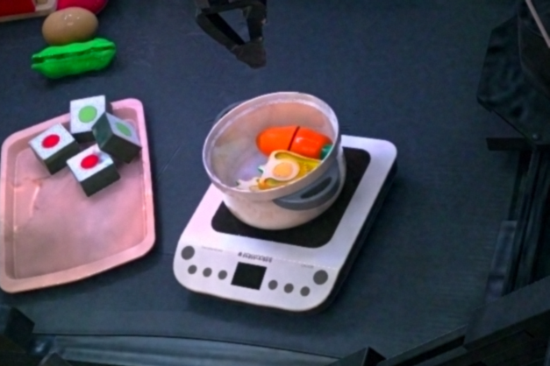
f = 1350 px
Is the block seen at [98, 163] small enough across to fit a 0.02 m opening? Nope.
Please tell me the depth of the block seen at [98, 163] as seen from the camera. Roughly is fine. 1.3 m.
